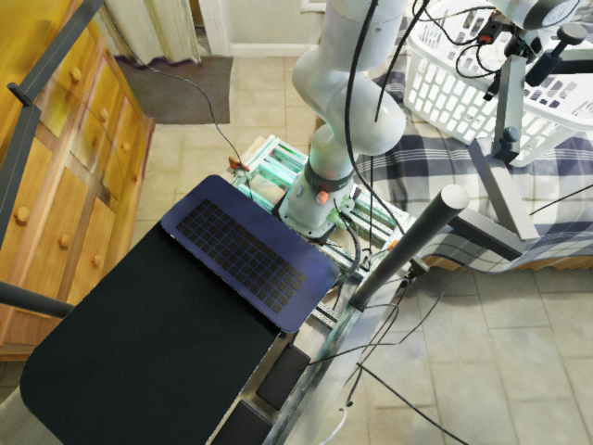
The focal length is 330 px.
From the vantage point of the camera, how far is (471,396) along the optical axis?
1.417 meters

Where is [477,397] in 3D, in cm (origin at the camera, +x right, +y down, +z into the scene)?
(78.5, 75.7, 141.6)

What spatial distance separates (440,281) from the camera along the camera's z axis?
5.348ft

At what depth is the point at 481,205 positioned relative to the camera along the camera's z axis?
3.486 ft

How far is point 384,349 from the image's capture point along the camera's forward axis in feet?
4.876

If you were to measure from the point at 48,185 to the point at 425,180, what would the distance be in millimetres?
1253

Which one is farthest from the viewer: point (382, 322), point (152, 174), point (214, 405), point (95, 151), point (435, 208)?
point (152, 174)

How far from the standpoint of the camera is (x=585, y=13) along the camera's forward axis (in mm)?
1382

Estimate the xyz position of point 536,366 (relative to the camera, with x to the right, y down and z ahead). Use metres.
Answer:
(1.081, 0.651, 1.476)

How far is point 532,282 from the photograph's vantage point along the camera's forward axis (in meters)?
1.643

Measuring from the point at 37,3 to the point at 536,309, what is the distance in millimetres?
2392

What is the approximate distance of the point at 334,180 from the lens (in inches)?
30.69

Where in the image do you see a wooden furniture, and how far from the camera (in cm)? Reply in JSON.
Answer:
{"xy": [89, 252], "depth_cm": 131.1}

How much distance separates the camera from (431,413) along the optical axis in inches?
54.50

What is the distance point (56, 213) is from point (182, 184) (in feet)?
2.431

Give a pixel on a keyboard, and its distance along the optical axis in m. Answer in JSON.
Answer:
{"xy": [299, 282], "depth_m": 0.650}

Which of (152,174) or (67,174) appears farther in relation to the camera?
(152,174)

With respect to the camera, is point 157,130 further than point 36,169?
Yes

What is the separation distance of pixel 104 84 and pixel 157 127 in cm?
56.5
